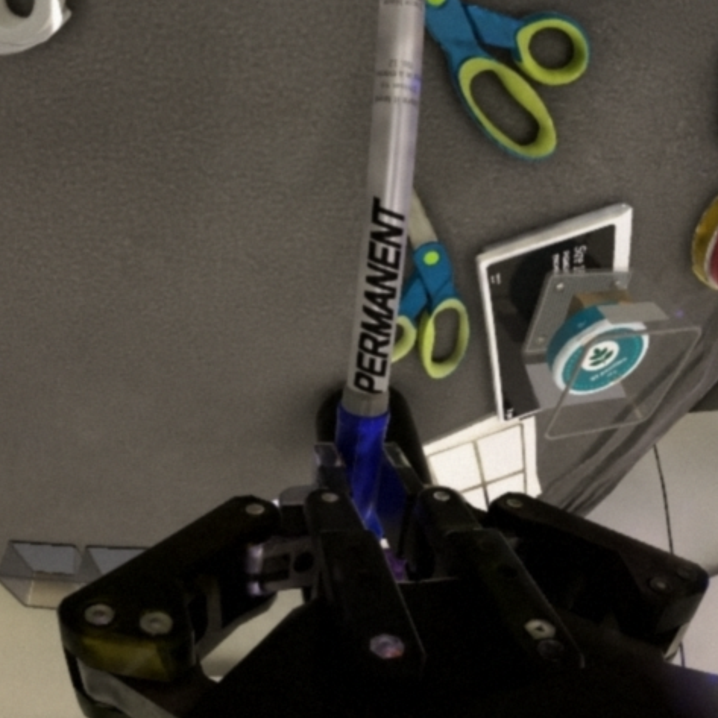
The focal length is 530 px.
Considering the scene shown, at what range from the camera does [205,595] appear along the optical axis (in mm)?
94

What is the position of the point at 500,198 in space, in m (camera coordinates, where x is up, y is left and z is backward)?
(0.101, -0.091, -0.316)

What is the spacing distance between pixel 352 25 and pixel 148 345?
24.8 centimetres

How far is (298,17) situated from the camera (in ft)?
0.709

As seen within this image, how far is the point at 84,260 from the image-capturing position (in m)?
0.288

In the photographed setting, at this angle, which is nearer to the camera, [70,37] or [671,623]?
[671,623]

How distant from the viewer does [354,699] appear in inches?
2.49

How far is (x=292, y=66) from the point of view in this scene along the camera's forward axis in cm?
23.4

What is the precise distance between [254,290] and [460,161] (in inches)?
6.03

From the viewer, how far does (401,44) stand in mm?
119

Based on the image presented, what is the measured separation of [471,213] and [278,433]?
24.6cm

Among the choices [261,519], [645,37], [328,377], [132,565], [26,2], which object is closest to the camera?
[132,565]

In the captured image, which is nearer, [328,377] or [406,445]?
[406,445]

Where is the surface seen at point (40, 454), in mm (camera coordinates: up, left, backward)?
(-90, 292, -415)

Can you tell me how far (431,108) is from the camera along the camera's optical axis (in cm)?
26.5

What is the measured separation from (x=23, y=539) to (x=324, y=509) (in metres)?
0.610

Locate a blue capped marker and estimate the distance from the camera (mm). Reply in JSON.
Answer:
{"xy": [406, 85], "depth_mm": 123}

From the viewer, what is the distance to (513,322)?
37.4 cm
